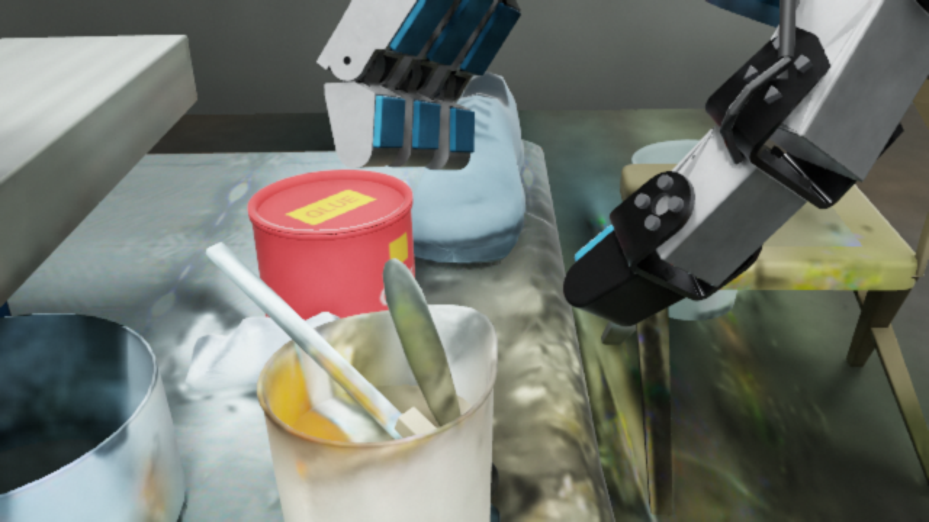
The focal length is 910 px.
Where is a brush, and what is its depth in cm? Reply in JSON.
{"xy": [269, 297], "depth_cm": 37.5}
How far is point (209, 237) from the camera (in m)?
0.761
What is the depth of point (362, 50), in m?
0.315
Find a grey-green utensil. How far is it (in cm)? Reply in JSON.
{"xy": [421, 340], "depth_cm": 36.6}
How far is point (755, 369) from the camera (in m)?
1.625
